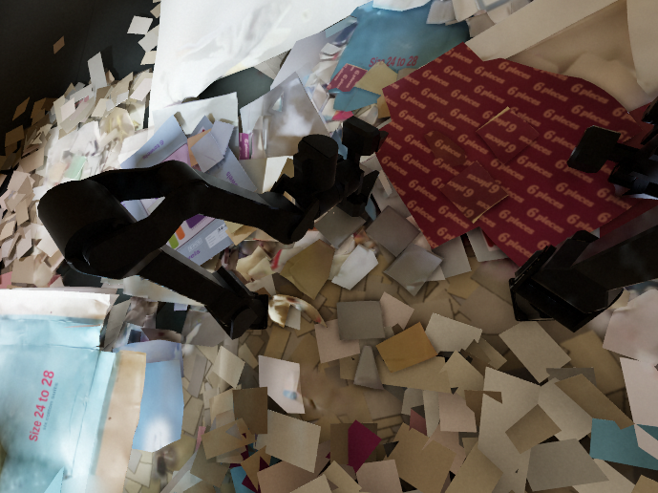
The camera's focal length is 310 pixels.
What distance is the dark red printed sheet located at (562,117) from the camera at (inches)? Return JSON.
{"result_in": 21.4}

What distance is the spot at pixel (128,71) from the camera at (inches)? Return JSON.
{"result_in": 45.2}

What distance is the spot at pixel (208,156) from the camera at (inches)? Return JSON.
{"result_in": 31.4}

What distance is the teal blue printed sheet located at (404,48) from the camera at (inches)? Return JSON.
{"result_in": 31.0}

What distance is the spot at pixel (270,324) from the camera at (inches)? Return JSON.
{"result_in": 26.4}

What distance is the spot at pixel (323,188) from the camera at (inches)? Return JSON.
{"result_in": 18.3}

